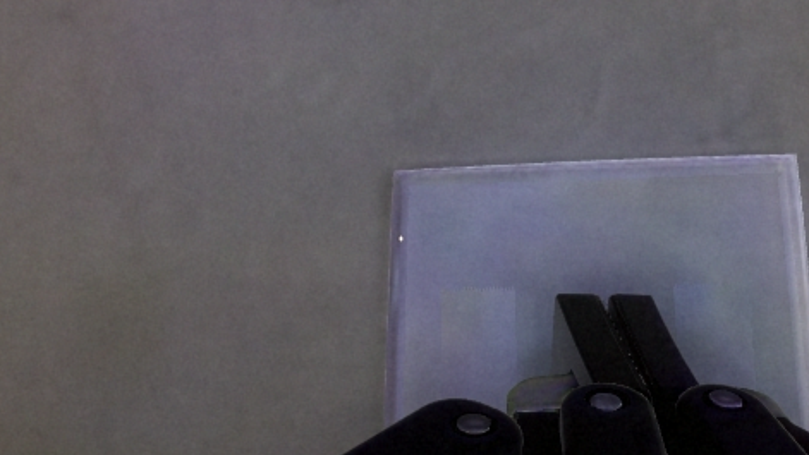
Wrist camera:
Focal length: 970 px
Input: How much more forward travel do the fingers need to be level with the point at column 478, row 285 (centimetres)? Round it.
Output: The point at column 478, row 285: 2 centimetres.
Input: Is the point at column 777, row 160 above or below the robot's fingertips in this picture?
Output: The point at column 777, row 160 appears above the robot's fingertips in the picture.
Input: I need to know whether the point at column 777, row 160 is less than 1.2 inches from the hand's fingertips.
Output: No.
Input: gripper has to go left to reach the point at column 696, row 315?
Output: No.
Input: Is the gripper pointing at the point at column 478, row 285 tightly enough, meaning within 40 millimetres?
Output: Yes.
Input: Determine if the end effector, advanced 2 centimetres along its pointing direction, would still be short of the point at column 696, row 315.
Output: No.
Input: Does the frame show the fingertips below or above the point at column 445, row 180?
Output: In the frame, the fingertips are below the point at column 445, row 180.
